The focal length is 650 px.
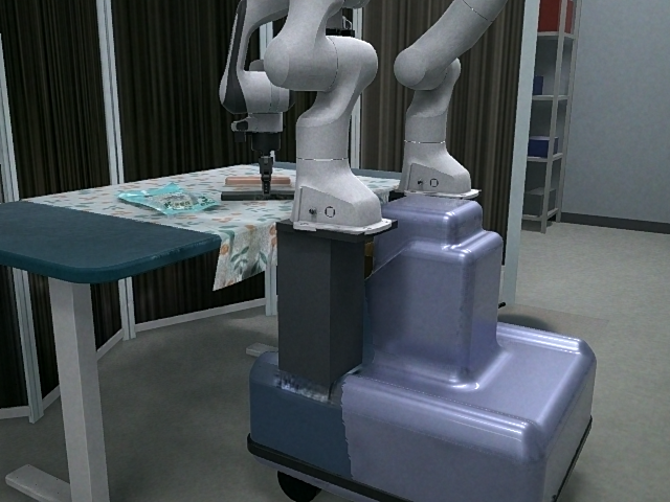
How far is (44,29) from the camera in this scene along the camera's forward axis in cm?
200.8

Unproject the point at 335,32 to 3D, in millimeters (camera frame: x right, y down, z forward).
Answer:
(2, -625, 1863)

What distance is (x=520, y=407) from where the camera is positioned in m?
1.369

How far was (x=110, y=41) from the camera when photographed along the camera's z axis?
239.4 centimetres

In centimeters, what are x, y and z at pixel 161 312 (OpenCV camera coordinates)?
(-72.8, 25.7, 273.4)

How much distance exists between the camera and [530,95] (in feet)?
9.371

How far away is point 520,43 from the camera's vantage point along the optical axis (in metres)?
2.838

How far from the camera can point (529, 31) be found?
280.4 centimetres

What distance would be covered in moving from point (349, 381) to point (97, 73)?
1.589 meters

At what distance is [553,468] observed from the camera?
132.5 cm

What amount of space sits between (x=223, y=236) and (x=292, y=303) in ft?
0.720

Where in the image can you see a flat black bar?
(238, 197)

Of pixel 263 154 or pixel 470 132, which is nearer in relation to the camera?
pixel 263 154

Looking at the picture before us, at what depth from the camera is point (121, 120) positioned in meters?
2.486

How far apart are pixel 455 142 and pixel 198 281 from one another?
132.6 cm

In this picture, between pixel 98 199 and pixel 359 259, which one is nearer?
pixel 359 259

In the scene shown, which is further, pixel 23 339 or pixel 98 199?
pixel 23 339

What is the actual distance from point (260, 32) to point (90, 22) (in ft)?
2.185
